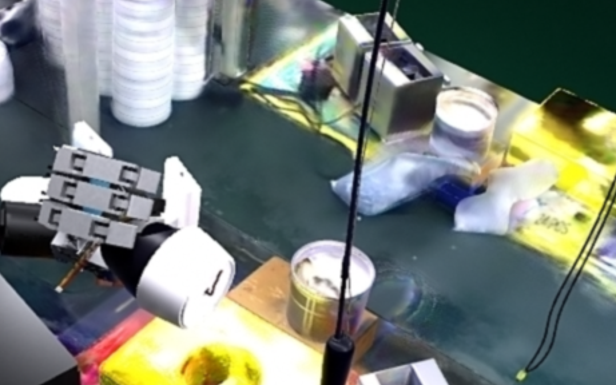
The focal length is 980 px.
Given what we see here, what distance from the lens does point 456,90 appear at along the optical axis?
193.7cm

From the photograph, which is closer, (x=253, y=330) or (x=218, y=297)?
(x=218, y=297)

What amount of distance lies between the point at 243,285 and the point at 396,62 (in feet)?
2.315

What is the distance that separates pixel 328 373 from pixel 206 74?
99.1cm

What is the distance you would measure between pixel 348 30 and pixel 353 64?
7.4 cm

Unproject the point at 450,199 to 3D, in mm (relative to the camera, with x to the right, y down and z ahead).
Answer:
(277, 14, 1894)

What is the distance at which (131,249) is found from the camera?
3.632 ft

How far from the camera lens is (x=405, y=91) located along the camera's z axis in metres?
1.965

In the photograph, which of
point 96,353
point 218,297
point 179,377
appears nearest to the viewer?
point 218,297

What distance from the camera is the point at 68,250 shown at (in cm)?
125.1

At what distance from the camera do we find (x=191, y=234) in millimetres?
1114

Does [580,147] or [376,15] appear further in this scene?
[376,15]

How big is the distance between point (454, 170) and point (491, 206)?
0.320ft

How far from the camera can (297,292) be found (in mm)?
1482

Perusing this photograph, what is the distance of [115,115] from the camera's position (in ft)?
6.610

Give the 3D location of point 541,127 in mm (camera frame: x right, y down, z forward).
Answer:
(482, -134, 2001)

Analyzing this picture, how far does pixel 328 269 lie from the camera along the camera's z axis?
5.091ft
